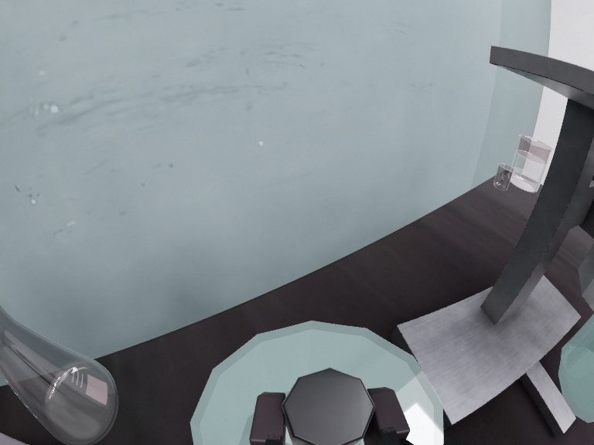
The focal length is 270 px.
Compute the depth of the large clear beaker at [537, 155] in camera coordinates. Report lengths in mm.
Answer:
406
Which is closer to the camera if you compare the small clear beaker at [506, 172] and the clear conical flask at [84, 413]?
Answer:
clear conical flask
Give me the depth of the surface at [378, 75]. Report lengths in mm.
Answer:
494
